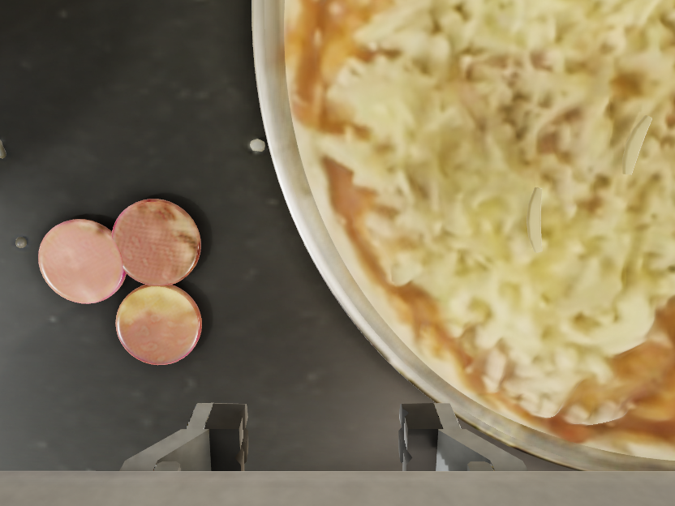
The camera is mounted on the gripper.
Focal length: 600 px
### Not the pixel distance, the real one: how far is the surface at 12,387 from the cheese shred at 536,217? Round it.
22 cm.

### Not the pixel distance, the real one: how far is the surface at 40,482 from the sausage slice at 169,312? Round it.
12 cm.

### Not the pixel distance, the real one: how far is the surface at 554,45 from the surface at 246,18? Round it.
11 cm.

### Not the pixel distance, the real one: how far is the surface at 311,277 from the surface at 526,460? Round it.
12 cm.

